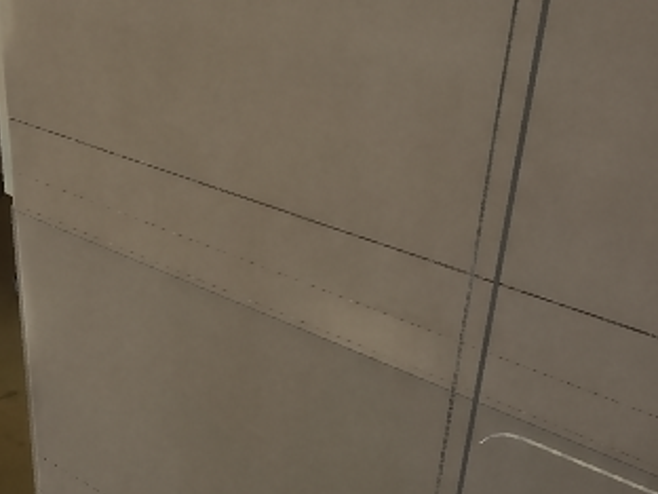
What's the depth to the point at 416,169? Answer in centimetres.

38.9cm

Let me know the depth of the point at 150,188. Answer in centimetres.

48.0cm

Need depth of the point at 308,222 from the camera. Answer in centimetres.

43.1cm

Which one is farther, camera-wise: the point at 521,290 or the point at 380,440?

The point at 380,440

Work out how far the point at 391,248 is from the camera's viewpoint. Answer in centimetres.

41.1cm

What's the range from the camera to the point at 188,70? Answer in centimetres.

43.5cm

